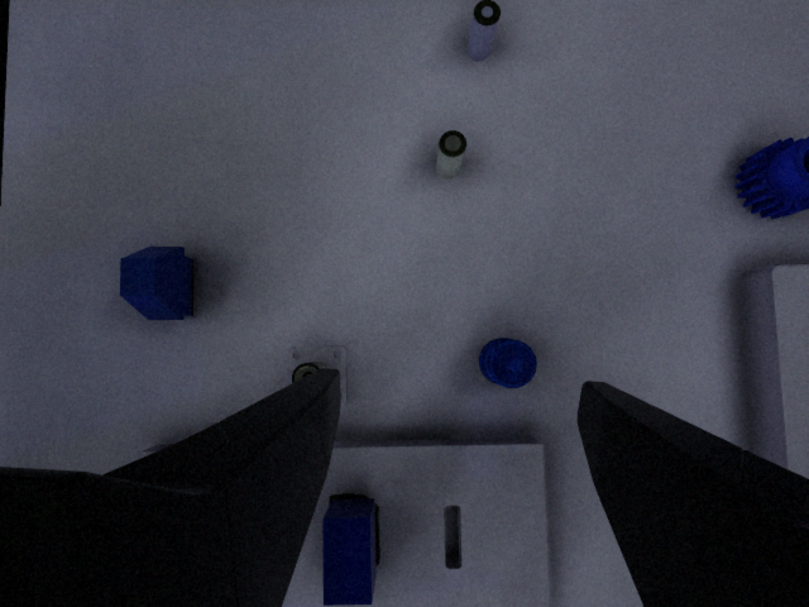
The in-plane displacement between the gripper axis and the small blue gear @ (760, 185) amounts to 9.0 cm to the right and 4.1 cm up.
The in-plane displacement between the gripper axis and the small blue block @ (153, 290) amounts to 7.8 cm to the left and 1.7 cm up.
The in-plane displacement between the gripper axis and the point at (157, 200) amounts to 9.3 cm to the left and 3.5 cm up.
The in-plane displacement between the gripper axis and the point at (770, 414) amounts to 9.1 cm to the right and 2.0 cm down.
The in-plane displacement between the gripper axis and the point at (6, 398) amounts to 13.6 cm to the left and 2.2 cm down.
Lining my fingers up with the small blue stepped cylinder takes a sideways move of 1.6 cm to the right.
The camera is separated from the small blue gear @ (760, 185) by 14.4 cm.
